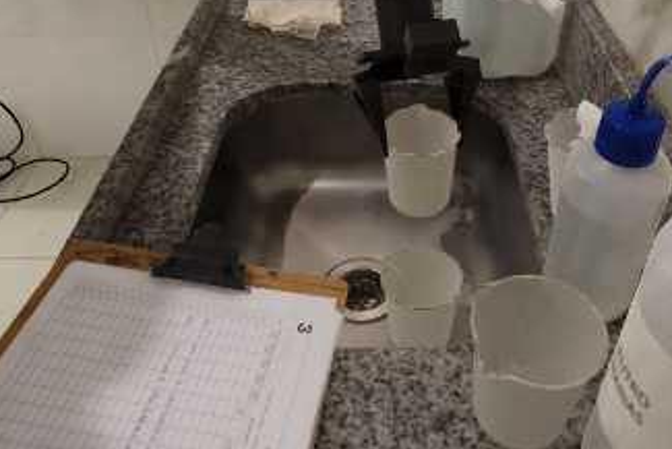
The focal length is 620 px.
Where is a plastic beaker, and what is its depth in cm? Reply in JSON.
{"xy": [544, 373], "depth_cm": 44.2}
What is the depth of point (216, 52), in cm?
80.4
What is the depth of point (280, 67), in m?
0.779
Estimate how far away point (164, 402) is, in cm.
40.5
